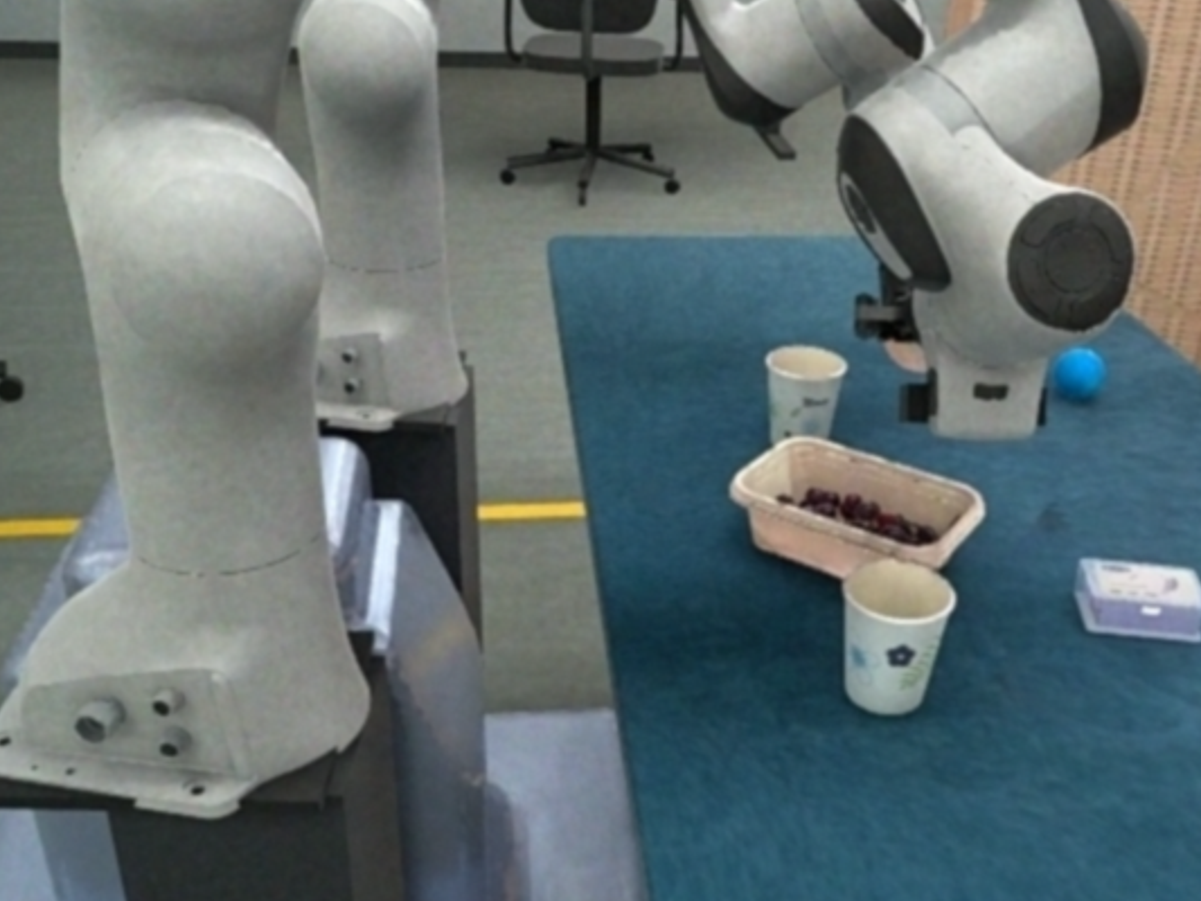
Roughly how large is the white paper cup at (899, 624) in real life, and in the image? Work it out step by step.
True size ≈ 10.2 cm
Edges: (899, 560), (899, 713)
Size in the image = 713 - 560 = 153 px
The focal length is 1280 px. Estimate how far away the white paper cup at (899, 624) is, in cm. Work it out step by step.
Distance = focal length · true size / size in the image = 1280 · 10.2 / 153 = 85.3 cm
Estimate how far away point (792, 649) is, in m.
0.913
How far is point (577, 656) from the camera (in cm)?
213.1
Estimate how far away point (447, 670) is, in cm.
110.1
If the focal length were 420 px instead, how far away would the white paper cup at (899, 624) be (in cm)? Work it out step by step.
Distance = focal length · true size / size in the image = 420 · 10.2 / 153 = 28.0 cm
